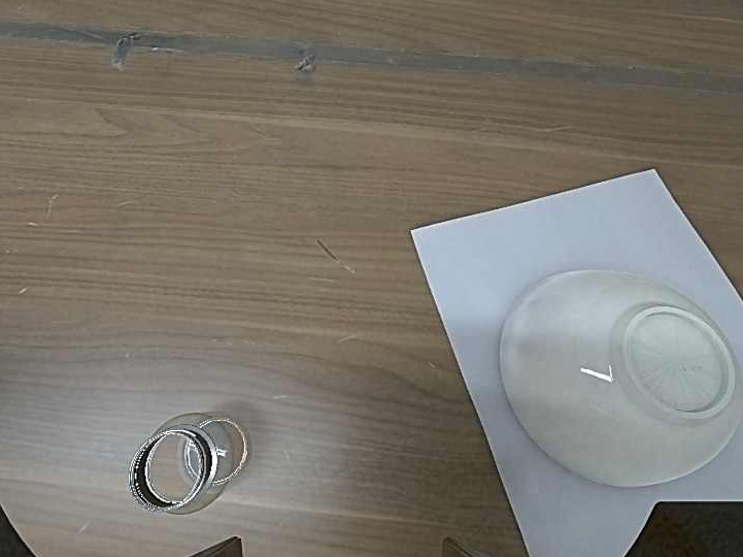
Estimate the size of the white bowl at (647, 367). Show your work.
Actual size ≈ 12.5 cm
Edges: (621, 271), (621, 485)
Size in the image = 485 - 271 = 214 px
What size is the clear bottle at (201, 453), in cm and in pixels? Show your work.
Actual size ≈ 7.2 cm
Edges: (136, 503), (243, 422)
Size in the image = √((243 - 136)² + (503 - 422)²) = 134 px
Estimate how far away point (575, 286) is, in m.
0.25
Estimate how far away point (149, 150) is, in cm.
32.1
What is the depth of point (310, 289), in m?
0.28
